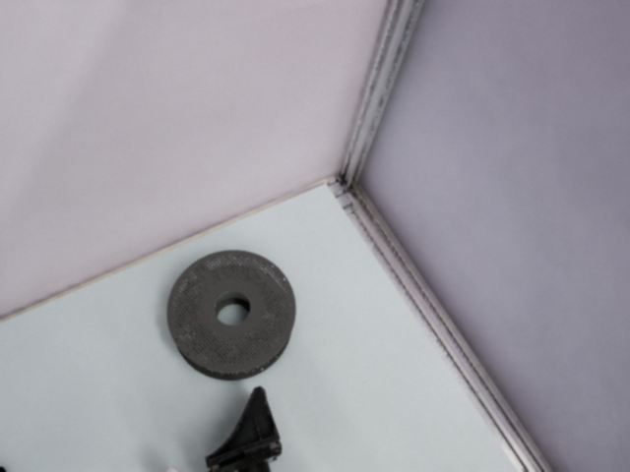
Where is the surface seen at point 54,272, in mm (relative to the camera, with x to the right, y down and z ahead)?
(-415, 59, 806)

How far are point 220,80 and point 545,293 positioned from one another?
1.690 feet

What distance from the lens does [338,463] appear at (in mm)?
778

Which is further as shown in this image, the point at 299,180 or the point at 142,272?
the point at 299,180

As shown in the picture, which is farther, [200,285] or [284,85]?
[200,285]

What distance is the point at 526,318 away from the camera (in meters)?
0.75

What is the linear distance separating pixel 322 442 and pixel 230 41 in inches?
23.36

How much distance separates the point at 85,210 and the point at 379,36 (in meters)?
0.49

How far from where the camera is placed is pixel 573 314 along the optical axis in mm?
659

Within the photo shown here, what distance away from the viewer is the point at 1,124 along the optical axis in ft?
1.70

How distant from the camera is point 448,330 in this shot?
37.17 inches

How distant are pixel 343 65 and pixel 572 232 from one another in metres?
0.39

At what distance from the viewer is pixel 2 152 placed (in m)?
0.55

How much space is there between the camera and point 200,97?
641mm

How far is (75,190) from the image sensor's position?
2.180 feet

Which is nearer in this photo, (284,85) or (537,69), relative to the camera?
(537,69)

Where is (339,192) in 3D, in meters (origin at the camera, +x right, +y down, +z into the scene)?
(0.048, -0.088, 1.015)
